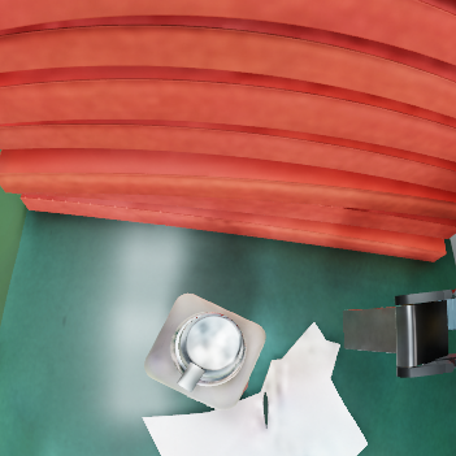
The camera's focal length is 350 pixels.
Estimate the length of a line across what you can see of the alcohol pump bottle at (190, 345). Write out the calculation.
True span ≈ 5.5 cm
Edges: (159, 331), (250, 373)
Span in the image = √((250 − 159)² + (373 − 331)²) = 100 px
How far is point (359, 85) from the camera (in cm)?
13.5
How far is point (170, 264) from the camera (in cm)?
28.7
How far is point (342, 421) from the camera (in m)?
0.237
